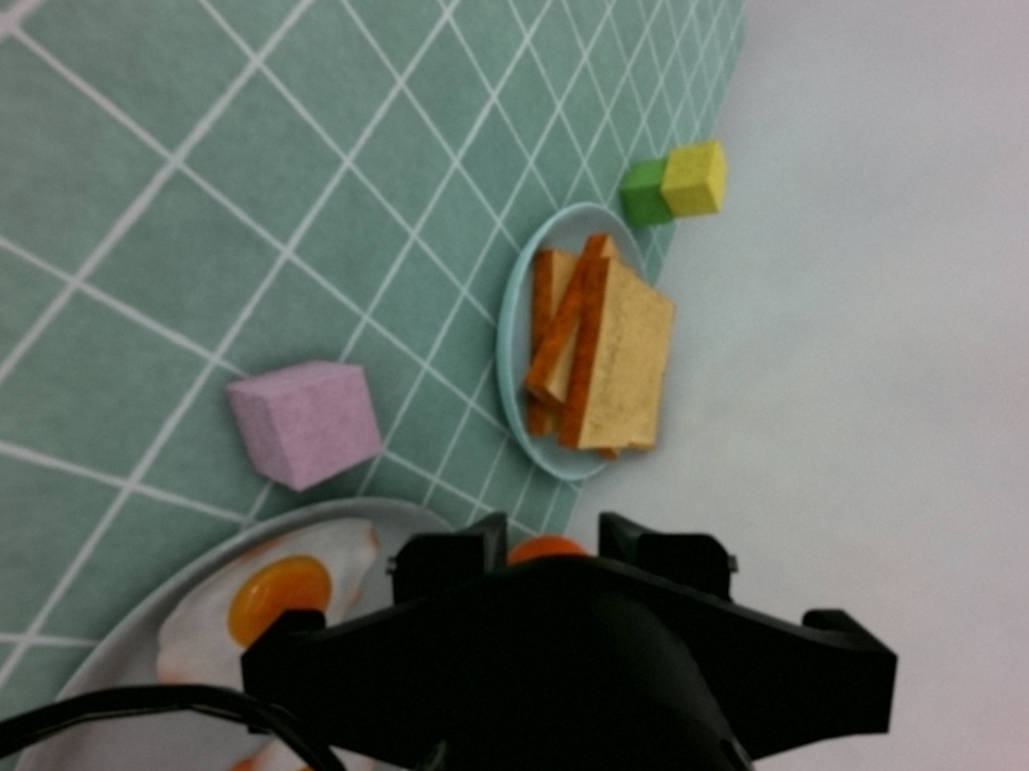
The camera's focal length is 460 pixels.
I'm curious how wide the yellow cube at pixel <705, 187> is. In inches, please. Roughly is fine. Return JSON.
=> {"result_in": 2}
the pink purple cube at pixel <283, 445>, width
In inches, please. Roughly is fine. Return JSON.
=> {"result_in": 2}
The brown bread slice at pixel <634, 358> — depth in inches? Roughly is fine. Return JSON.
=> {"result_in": 12}
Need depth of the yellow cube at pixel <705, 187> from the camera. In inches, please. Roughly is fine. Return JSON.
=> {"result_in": 13}
